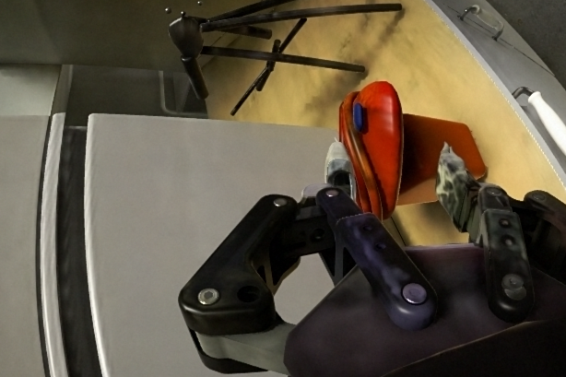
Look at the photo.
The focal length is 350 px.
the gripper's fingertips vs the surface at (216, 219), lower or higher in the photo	Higher.
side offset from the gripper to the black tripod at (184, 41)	Left: 17.2 cm.
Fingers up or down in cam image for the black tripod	Up.
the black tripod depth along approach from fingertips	16.6 cm.
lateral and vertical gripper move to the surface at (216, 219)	Left: 11.8 cm, down: 7.5 cm.
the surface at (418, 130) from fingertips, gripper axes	Right: 3.7 cm, down: 1.3 cm, forward: 7.9 cm.
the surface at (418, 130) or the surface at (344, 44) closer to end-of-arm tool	The surface at (418, 130).
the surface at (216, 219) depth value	26.1 cm.
